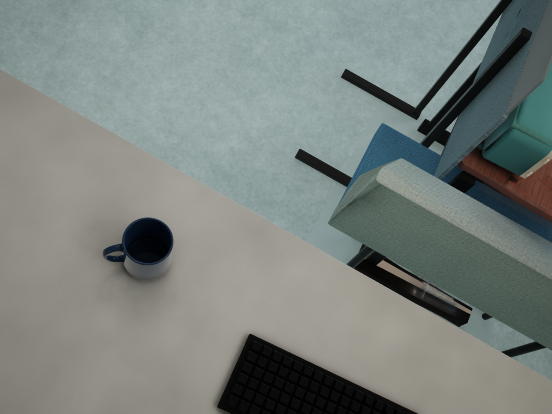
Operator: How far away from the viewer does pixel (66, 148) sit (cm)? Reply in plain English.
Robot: Somewhere near 113 cm.
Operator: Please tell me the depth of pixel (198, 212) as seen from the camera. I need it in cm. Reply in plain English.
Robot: 113 cm.
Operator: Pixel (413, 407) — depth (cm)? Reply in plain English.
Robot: Roughly 108 cm.
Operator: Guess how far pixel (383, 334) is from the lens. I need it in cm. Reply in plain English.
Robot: That's 112 cm.
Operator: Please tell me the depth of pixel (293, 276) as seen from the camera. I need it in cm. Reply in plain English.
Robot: I'd estimate 113 cm.
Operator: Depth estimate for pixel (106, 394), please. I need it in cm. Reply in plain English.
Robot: Looks like 99 cm.
